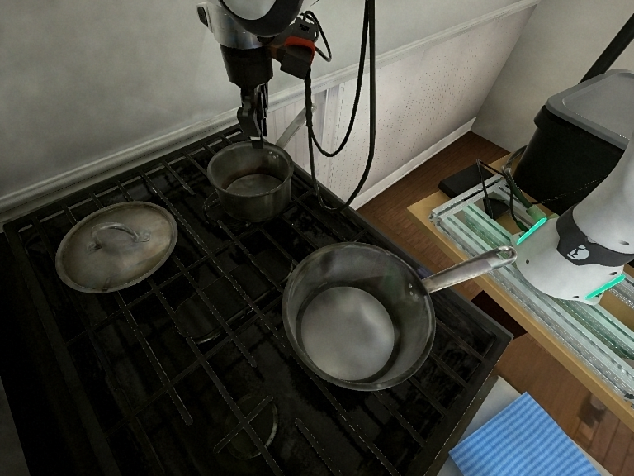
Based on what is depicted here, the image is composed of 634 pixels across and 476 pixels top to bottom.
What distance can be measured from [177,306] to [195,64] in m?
0.548

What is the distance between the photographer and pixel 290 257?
51.4 centimetres

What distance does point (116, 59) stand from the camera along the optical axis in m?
0.561

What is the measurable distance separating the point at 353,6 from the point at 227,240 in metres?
0.809

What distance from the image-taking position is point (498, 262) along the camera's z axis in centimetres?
40.1

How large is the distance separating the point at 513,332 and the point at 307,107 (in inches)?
28.23

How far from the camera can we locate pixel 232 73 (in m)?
0.435

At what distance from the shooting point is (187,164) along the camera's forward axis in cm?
70.0

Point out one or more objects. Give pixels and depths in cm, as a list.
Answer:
- large silver pot (380, 298): 47.1 cm
- black stovetop (68, 366): 39.3 cm
- silver lid (101, 264): 47.8 cm
- small silver pot (253, 199): 49.5 cm

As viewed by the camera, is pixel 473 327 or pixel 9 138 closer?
pixel 473 327

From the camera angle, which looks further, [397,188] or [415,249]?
[397,188]

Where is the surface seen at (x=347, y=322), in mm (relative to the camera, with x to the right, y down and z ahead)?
(47, 132, 446)

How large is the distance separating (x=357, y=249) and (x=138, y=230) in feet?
1.315

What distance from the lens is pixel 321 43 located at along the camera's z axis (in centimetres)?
86.6

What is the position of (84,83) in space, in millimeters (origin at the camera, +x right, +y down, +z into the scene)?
(-449, -298, 550)

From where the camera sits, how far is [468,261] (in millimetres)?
406

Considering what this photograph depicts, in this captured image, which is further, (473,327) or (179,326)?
(473,327)

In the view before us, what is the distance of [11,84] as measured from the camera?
48.6cm
